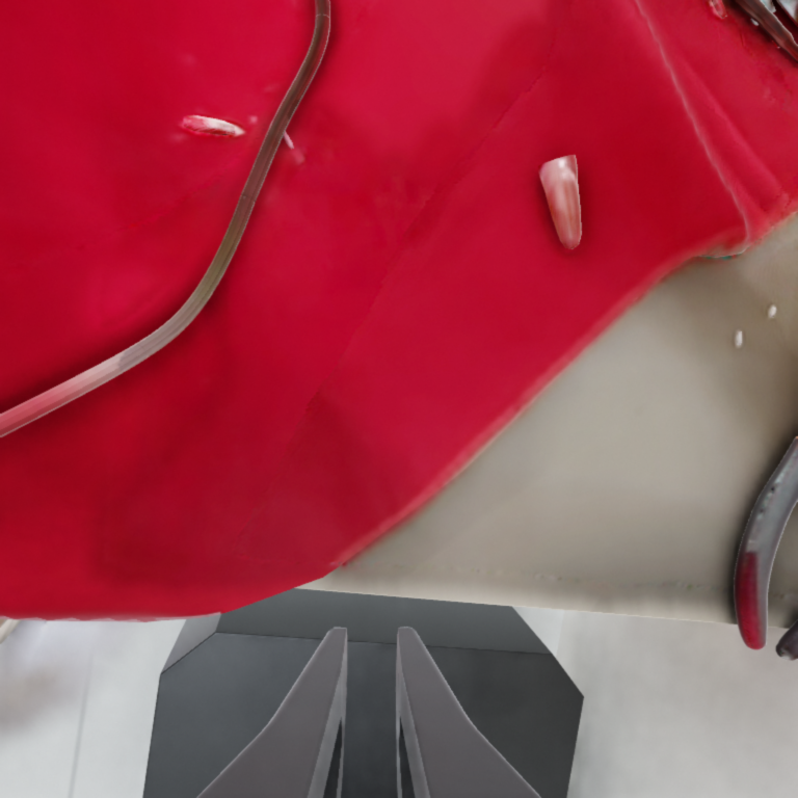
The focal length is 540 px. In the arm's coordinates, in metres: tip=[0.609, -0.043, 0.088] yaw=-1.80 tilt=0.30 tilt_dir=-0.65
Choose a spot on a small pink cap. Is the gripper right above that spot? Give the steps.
Small pink cap: at (565, 189)
Where the gripper would land: (344, 532)
Gap right in the picture ≈ 0.070 m
Gap up in the picture ≈ 0.115 m
Picture right, in the arm's axes = (cos(yaw), sin(yaw)) = (cos(-1.80), sin(-1.80)) = (-0.227, -0.974)
Picture up, in the arm's axes = (-sin(yaw), cos(yaw)) = (0.974, -0.227)
Move = gap right × picture right + gap up × picture up = 0.070 × (-0.227, -0.974) + 0.115 × (0.974, -0.227) = (0.096, -0.094) m
New position = tip + move = (0.609, -0.043) + (0.096, -0.094) = (0.705, -0.137) m
Distance to move = √(0.096² + (-0.094)²) = 0.134 m
Lined up (within 0.02 m)? 0.134 ≥ 0.02, so no
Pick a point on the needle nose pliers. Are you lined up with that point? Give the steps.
Needle nose pliers: at (752, 599)
Where the gripper would land: (344, 532)
Gap right in the picture ≈ 0.151 m
Gap up in the picture ≈ -0.027 m
Picture right, in the arm's axes = (cos(yaw), sin(yaw)) = (cos(-1.80), sin(-1.80)) = (-0.227, -0.974)
Picture up, in the arm's axes = (-sin(yaw), cos(yaw)) = (0.974, -0.227)
Move = gap right × picture right + gap up × picture up = 0.151 × (-0.227, -0.974) + (-0.027) × (0.974, -0.227) = (-0.061, -0.141) m
New position = tip + move = (0.609, -0.043) + (-0.061, -0.141) = (0.548, -0.184) m
Distance to move = √((-0.061)² + (-0.141)²) = 0.154 m
Lined up (within 0.02 m)? 0.154 ≥ 0.02, so no
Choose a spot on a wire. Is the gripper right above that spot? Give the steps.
Wire: at (162, 336)
Where the gripper would land: (344, 532)
Gap right in the picture ≈ -0.053 m
Gap up in the picture ≈ 0.063 m
Picture right, in the arm's axes = (cos(yaw), sin(yaw)) = (cos(-1.80), sin(-1.80)) = (-0.227, -0.974)
Picture up, in the arm's axes = (-sin(yaw), cos(yaw)) = (0.974, -0.227)
Move = gap right × picture right + gap up × picture up = -0.053 × (-0.227, -0.974) + 0.063 × (0.974, -0.227) = (0.073, 0.037) m
New position = tip + move = (0.609, -0.043) + (0.073, 0.037) = (0.682, -0.006) m
Distance to move = √(0.073² + 0.037²) = 0.082 m
Lined up (within 0.02 m)? 0.082 ≥ 0.02, so no
